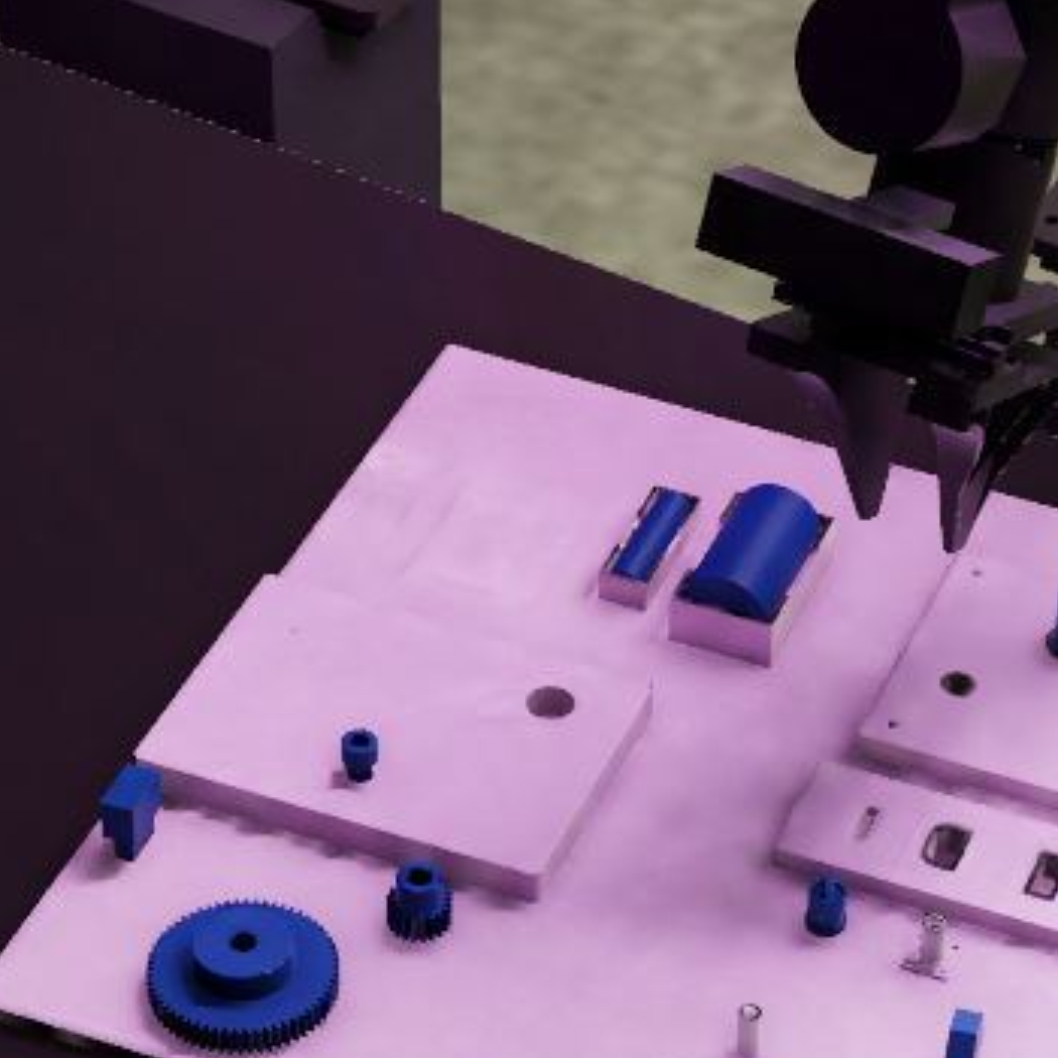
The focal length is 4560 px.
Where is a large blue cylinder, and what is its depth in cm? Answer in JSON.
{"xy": [748, 548], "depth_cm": 162.9}
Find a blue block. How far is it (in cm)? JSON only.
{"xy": [125, 826], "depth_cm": 151.9}
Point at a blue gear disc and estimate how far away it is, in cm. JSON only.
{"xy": [288, 959], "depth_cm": 147.8}
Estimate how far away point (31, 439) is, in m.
1.708
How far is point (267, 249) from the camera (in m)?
1.809
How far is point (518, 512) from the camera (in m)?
1.687
